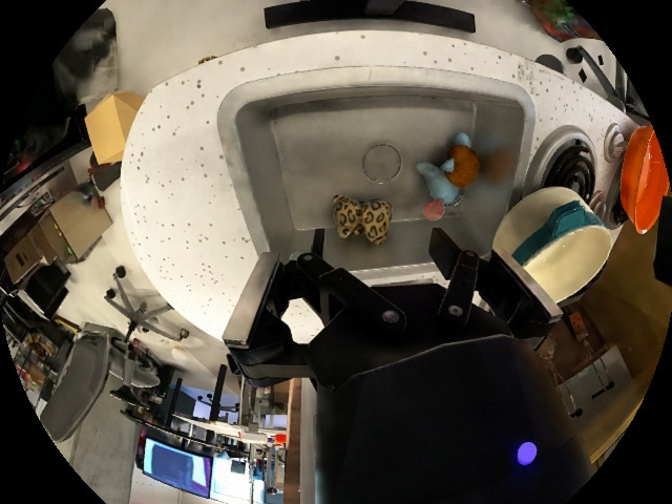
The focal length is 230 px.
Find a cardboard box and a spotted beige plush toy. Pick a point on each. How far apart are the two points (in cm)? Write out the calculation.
Cardboard box: at (85, 226), depth ≈ 60.6 cm
Spotted beige plush toy: at (378, 216), depth ≈ 22.3 cm
Gap in the image plane ≈ 114.8 cm
Depth gap = 60.6 - 22.3 = 38.3 cm
Total distance = √(gap in the image plane² + depth gap²) = √(114.8² + 38.3²) = 121.0 cm
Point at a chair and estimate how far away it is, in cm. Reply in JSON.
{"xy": [99, 357], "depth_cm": 63.3}
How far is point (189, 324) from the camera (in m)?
1.291
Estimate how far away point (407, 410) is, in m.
0.035
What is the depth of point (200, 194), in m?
0.168
